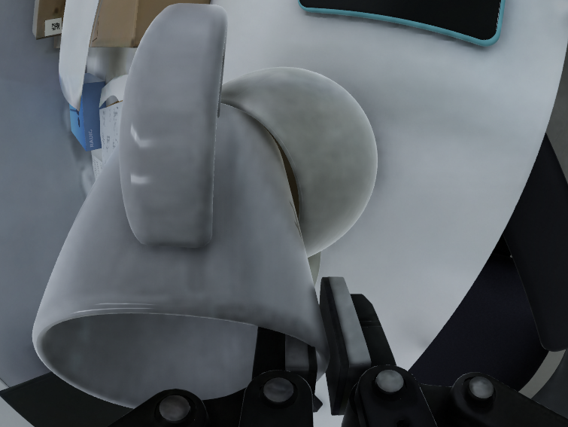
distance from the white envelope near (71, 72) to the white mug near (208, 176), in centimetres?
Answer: 43.9
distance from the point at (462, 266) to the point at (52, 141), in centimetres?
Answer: 74.6
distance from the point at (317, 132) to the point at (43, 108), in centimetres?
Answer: 65.1
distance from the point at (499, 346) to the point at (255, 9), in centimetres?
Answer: 58.4
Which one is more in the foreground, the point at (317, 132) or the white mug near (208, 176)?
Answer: white mug near (208, 176)
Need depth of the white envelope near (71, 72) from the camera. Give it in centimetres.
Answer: 30.6
